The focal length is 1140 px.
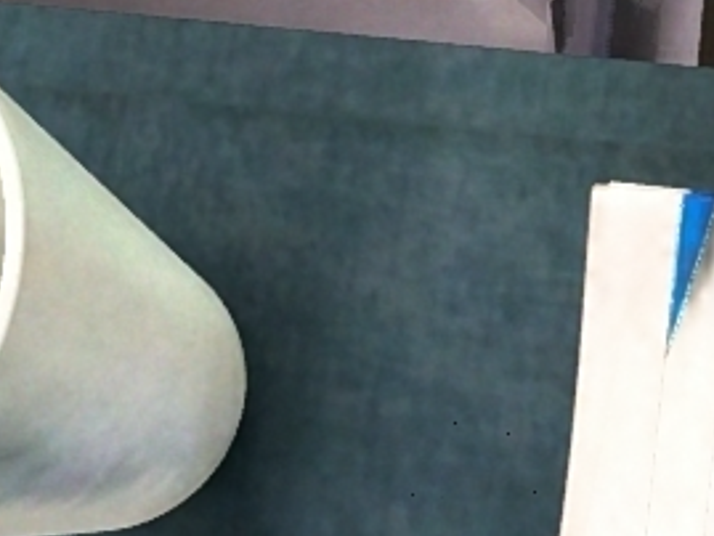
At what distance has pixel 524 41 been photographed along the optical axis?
469mm

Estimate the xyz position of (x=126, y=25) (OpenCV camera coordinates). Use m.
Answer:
(-0.052, -0.056, 0.293)

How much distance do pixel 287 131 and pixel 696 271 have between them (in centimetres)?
15.2

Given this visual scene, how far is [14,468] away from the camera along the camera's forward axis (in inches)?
6.87

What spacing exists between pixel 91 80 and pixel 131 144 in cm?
1.9

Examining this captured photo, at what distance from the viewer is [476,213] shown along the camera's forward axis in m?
0.260

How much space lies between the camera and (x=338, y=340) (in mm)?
260

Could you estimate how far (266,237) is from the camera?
0.270m

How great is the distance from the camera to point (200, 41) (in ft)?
0.942

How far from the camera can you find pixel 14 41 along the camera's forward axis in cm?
29.9

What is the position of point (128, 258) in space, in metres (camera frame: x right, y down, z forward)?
(-0.036, -0.001, 0.196)

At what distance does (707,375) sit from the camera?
0.442 ft

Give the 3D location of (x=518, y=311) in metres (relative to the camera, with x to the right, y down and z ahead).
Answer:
(0.036, 0.010, 0.251)

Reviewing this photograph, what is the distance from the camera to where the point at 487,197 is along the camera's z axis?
0.260 metres
